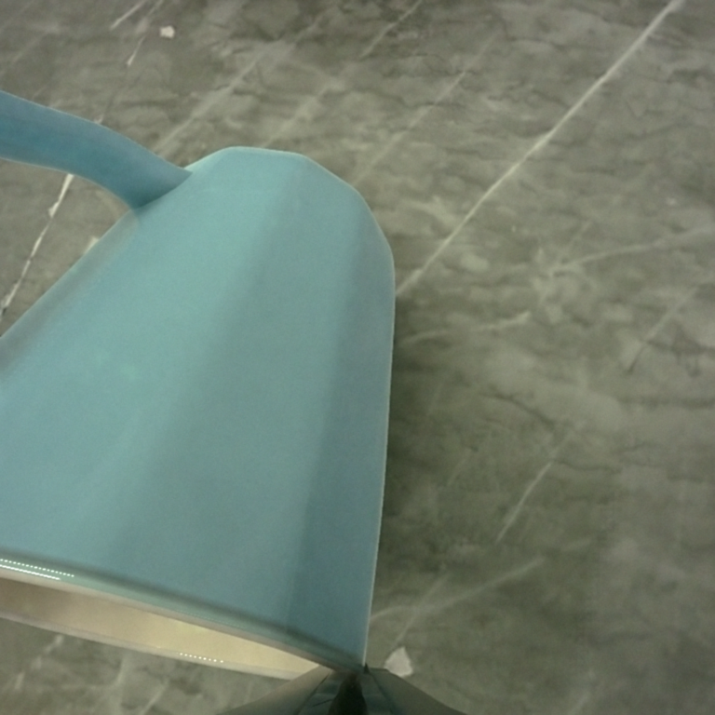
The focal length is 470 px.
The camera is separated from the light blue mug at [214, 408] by 6.4 cm.
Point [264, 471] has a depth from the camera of 6.4 cm.
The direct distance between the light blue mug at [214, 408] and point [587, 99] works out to 18.8 cm.
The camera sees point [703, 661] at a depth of 14.6 cm.
